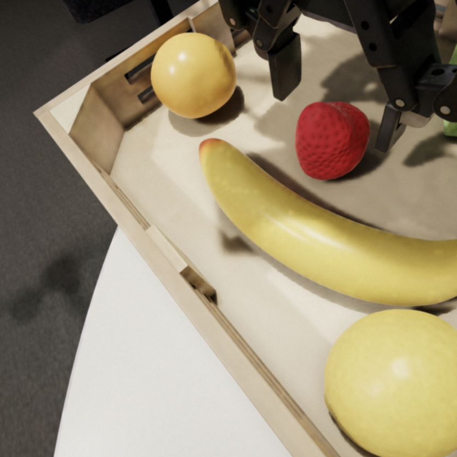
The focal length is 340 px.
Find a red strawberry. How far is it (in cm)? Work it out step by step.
Position in the image: (320, 151)
Opposite edges: (332, 102), (332, 178)
Span in pixels = 178 - 102 = 76 px
True span ≈ 4.5 cm
Distance = focal length × true span / span in pixels = 340 × 4.5 / 76 = 20.1 cm
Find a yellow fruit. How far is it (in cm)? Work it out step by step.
Position in the image: (199, 82)
Opposite edges: (155, 56), (232, 94)
Span in pixels = √((232 - 155)² + (94 - 56)²) = 86 px
True span ≈ 5.7 cm
Distance = focal length × true span / span in pixels = 340 × 5.7 / 86 = 22.5 cm
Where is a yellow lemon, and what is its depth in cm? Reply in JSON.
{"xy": [394, 395], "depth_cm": 11.4}
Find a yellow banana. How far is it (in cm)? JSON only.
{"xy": [447, 271], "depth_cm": 15.0}
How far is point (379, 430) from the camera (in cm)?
11.5
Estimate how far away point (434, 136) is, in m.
0.221
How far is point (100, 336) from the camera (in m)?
0.198
